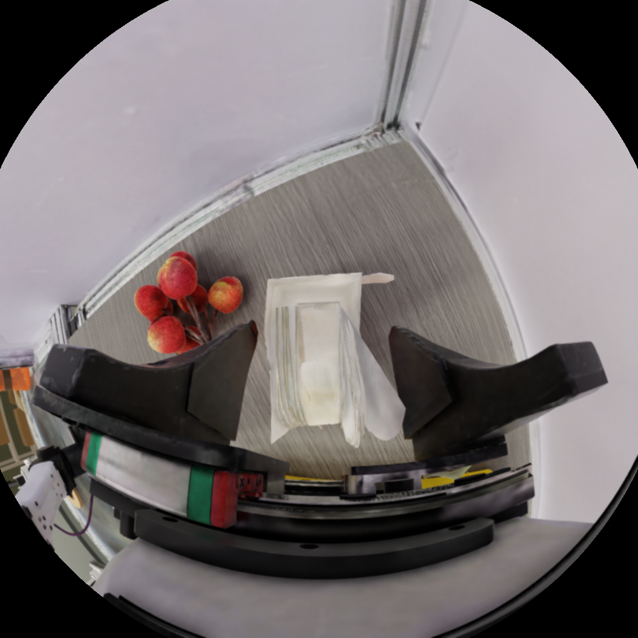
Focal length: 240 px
[INFO] the point at <223, 261> camera depth: 27.8 cm
[INFO] TCP lateral offset to the point at <384, 303>: 6.9 cm to the right
[INFO] tool tip to the point at <384, 303> along axis: 8.7 cm
